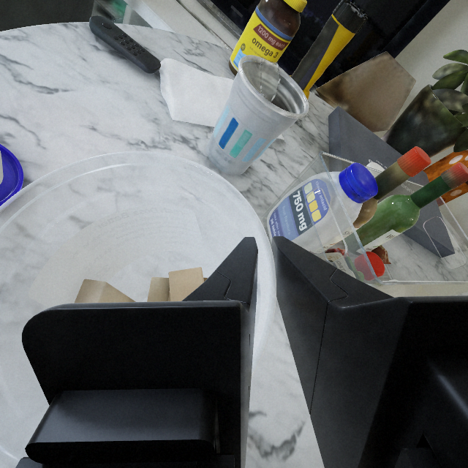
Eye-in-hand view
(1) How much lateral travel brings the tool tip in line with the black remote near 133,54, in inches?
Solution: Left 6.0 in
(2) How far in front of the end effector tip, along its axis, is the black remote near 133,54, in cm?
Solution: About 39.9 cm
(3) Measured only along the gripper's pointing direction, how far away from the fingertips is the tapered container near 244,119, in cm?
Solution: About 26.6 cm
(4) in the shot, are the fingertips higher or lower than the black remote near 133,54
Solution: Lower
